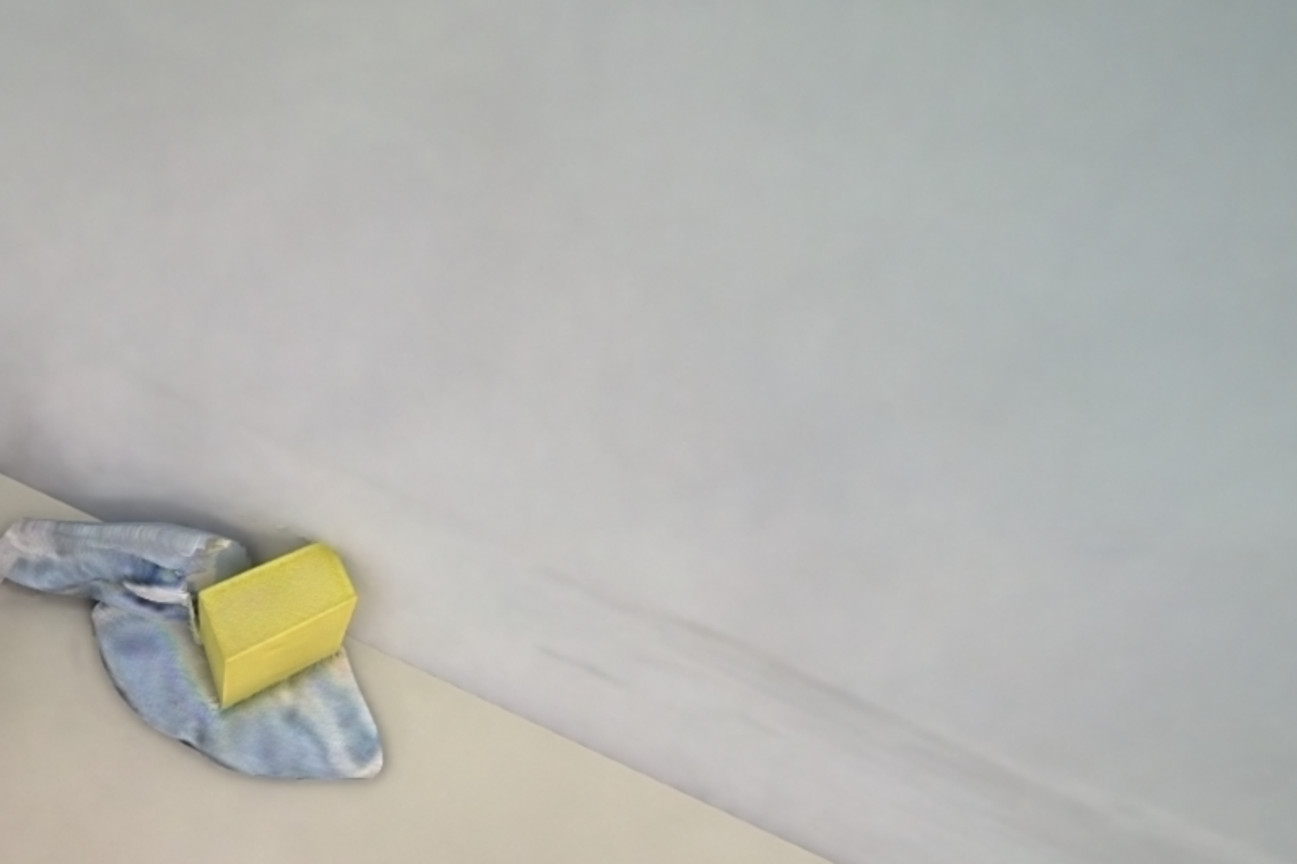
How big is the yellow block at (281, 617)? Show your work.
Physical size ≈ 11.7 cm
Edges: (207, 652), (352, 585)
Apparent size = √((352 - 207)² + (652 - 585)²) = 160 px
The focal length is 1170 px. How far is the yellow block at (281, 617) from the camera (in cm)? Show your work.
Distance from the camera = focal length × physical size / apparent size = 1170 × 11.7 / 160 = 85.6 cm
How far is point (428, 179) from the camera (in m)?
0.560
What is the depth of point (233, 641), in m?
0.770
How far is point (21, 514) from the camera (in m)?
0.909
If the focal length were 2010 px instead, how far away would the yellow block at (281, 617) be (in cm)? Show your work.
Distance from the camera = focal length × physical size / apparent size = 2010 × 11.7 / 160 = 147.0 cm
